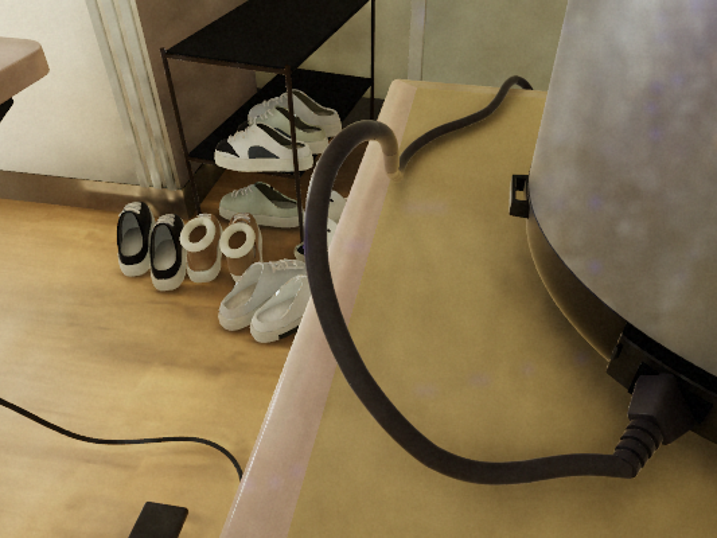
(1) what depth is the brown shoe at pixel (203,245) at
[mm]
Solution: The camera is 1389 millimetres from the brown shoe at pixel (203,245).
(2) Under 100 millimetres from the camera, the point at (316,534)? Answer yes or no.
Solution: no
(3) What's the range from the camera to the white trainer at pixel (277,151) in mm?
Solution: About 1408 millimetres from the camera.
(4) Depth check: which is nearer the camera, the point at (154,531) or the point at (437,498)?
Solution: That's the point at (437,498).
(5) Give me the depth of the power plug at pixel (640,440). [mm]
Solution: Depth: 193 millimetres.
(6) Can you tell me whether the dark cable at pixel (393,423) or the point at (366,295) is closer to the camera?
Solution: Going with the dark cable at pixel (393,423).
(7) Depth to the shoe rack at pixel (292,24), please. [mm]
Solution: Approximately 1482 millimetres.
(8) hey which is further back, the point at (132,27) or the point at (577,526)
Solution: That's the point at (132,27).
